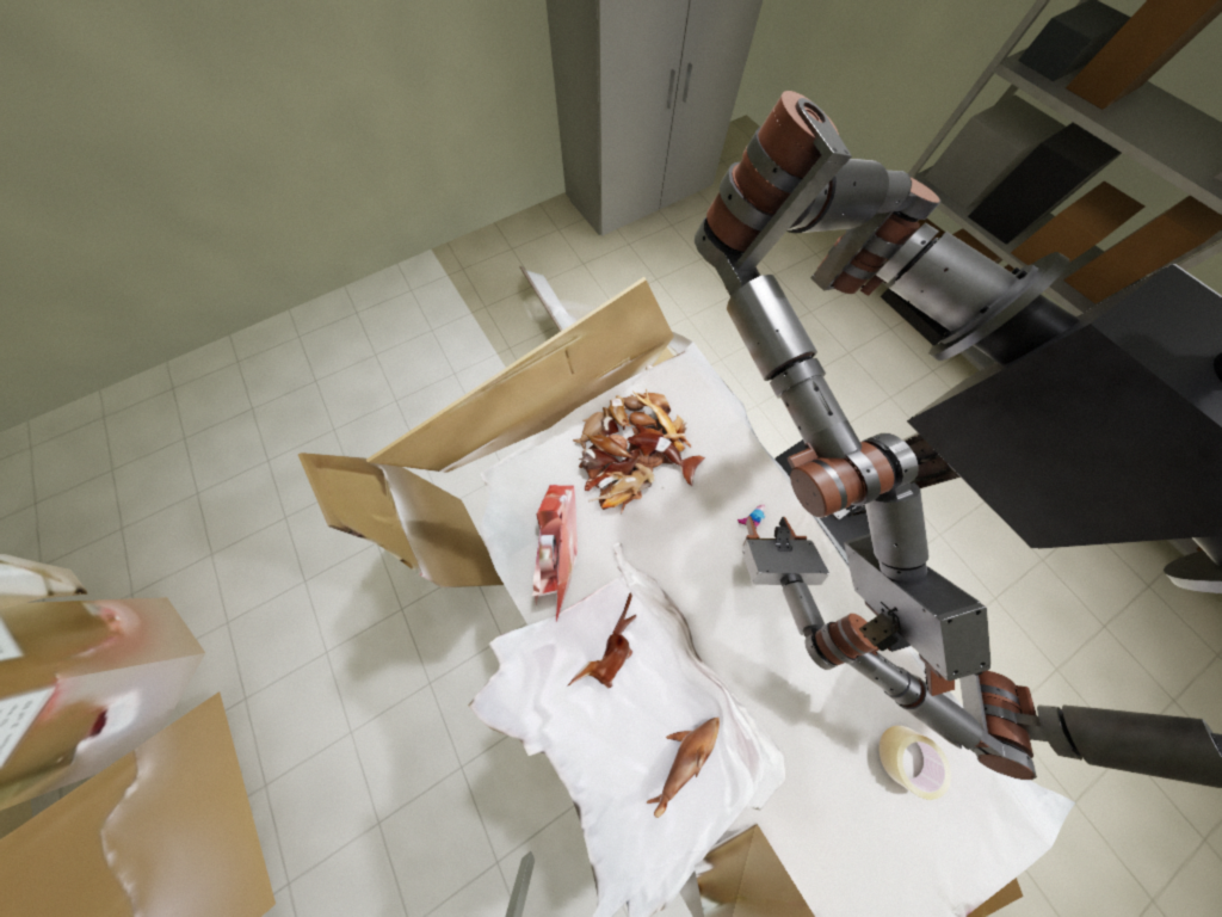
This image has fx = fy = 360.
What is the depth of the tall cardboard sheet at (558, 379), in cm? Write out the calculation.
True span ~ 72.9 cm
Edge pixels: (423, 469), (662, 312)
Span in pixels = sqrt((662 - 423)**2 + (469 - 312)**2) = 286 px
Distance = focal length * true span / span in pixels = 360 * 72.9 / 286 = 91.8 cm
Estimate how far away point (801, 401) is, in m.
0.37
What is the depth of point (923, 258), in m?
0.54
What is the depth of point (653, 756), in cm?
71.9
